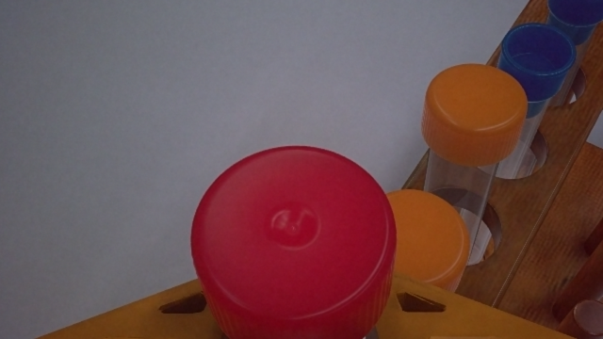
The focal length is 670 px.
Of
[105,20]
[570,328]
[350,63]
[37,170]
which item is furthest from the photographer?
[105,20]

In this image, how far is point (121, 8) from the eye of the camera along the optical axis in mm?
341

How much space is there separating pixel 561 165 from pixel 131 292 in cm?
16.2

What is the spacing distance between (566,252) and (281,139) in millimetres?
124

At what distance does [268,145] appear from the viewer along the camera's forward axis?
290 millimetres

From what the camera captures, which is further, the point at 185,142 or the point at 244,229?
the point at 185,142

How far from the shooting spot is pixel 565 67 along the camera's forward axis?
0.481ft

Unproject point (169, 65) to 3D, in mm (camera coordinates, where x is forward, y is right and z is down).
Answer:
(319, -63, -50)

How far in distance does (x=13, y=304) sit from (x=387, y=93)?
7.06 inches

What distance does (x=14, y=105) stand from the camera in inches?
12.10

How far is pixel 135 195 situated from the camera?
27.8 centimetres

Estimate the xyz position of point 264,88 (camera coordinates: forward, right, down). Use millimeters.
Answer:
(308, -17, -37)

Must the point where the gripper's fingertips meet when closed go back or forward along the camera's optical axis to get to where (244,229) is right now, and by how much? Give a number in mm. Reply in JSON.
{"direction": "back", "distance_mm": 32}

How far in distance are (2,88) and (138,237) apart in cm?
11.0

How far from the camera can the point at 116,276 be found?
0.258 m

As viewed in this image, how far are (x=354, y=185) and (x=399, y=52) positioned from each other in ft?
0.854

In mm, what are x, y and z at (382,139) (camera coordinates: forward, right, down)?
(290, 36, -13)

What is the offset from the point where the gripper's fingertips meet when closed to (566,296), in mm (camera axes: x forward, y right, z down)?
(117, 85, 22)

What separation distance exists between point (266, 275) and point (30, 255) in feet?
0.746

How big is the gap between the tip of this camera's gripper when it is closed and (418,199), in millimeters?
36

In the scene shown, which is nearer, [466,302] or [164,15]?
[466,302]

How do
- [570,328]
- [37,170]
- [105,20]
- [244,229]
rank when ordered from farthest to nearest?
[105,20]
[37,170]
[570,328]
[244,229]

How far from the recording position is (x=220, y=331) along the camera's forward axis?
0.245 feet

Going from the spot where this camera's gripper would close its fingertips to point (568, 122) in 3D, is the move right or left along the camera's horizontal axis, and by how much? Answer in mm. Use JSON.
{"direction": "right", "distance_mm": 73}

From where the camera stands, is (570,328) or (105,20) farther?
(105,20)

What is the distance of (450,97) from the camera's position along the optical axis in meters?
0.137

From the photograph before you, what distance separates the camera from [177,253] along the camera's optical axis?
26.2cm
